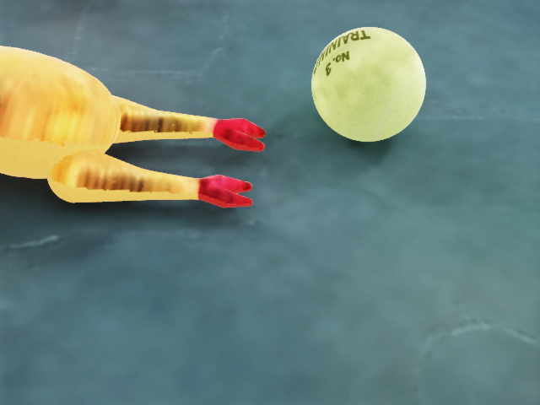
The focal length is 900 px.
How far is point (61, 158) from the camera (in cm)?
46.8
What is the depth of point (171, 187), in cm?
47.7
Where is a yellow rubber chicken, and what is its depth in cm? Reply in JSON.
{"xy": [40, 106], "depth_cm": 45.6}
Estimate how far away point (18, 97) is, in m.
0.46
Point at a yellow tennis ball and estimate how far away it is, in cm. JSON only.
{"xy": [363, 82], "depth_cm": 49.5}
